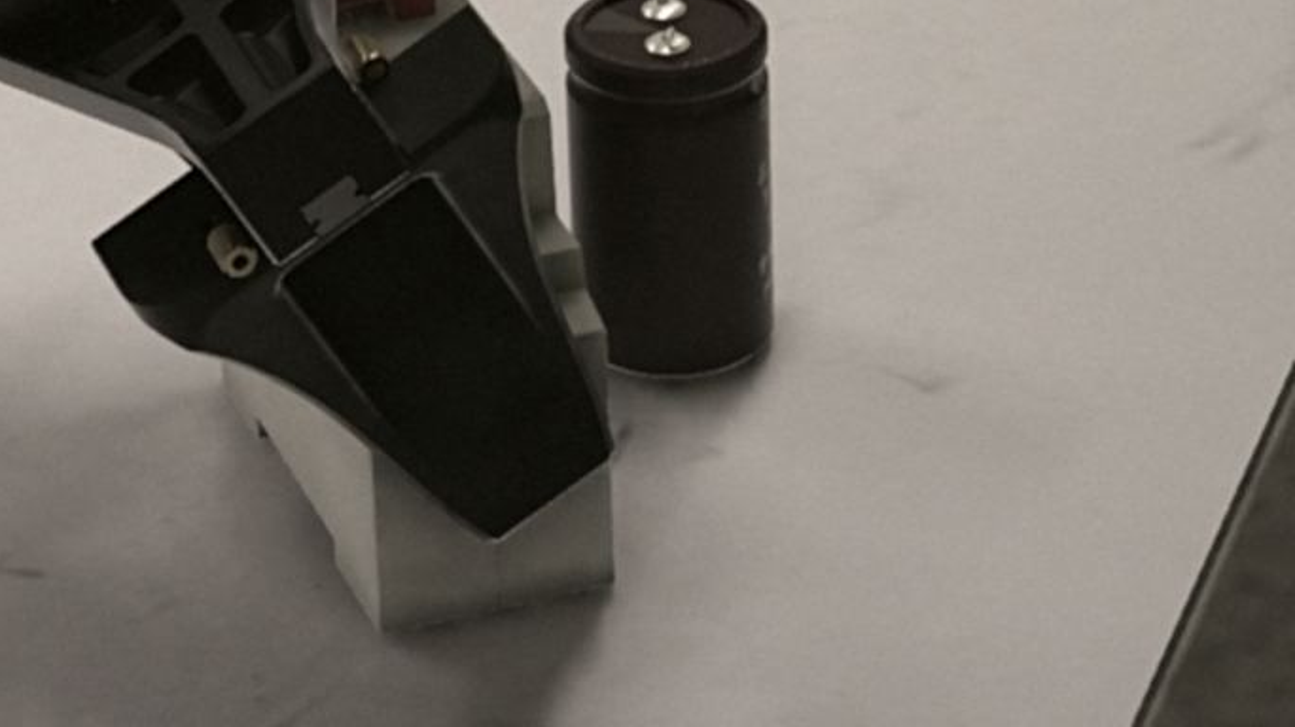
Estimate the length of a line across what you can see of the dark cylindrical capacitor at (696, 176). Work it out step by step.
Physical size: about 2.8 cm
Edges: (568, 180), (770, 174)
Size in the image = sqrt((770 - 568)^2 + (180 - 174)^2) = 202 px
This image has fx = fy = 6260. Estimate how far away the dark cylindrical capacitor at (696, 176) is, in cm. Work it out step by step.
Distance from the camera = focal length * physical size / size in the image = 6260 * 2.8 / 202 = 86.8 cm
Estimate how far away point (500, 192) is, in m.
0.776
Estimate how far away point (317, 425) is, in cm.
83.4
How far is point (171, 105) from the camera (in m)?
0.761
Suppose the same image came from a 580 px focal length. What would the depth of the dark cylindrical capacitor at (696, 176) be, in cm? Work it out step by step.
Distance from the camera = focal length * physical size / size in the image = 580 * 2.8 / 202 = 8.0 cm
